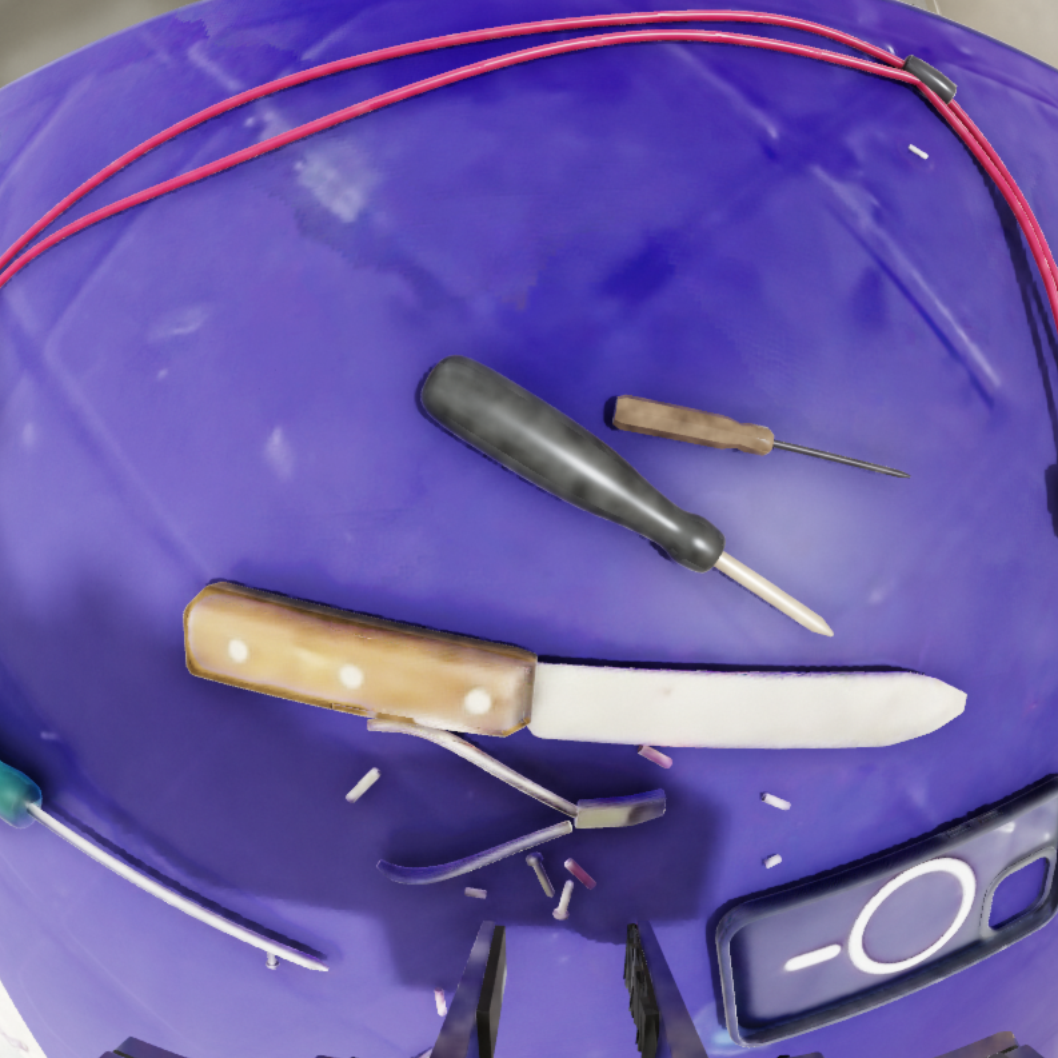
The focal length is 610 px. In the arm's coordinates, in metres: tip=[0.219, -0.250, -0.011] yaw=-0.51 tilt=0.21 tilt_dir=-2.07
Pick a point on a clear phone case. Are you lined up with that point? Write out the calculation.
Clear phone case: at (773, 942)
Spot straight below the gripper: (565, 924)
Gap right in the image ≈ 0.070 m
Gap up in the image ≈ -0.013 m
Image right, in the arm's axes = (cos(yaw), sin(yaw)) = (cos(-0.51), sin(-0.51)) = (0.873, -0.488)
Image up, in the arm's axes = (-sin(yaw), cos(yaw)) = (0.488, 0.873)
Move = gap right × image right + gap up × image up = 0.070 × (0.873, -0.488) + (-0.013) × (0.488, 0.873) = (0.055, -0.046) m
Goal = tip + move = (0.219, -0.250) + (0.055, -0.046) = (0.274, -0.296) m
Distance to move = √(0.055² + (-0.046)²) = 0.072 m
Lined up (within 0.02 m)? 0.072 ≥ 0.02, so no
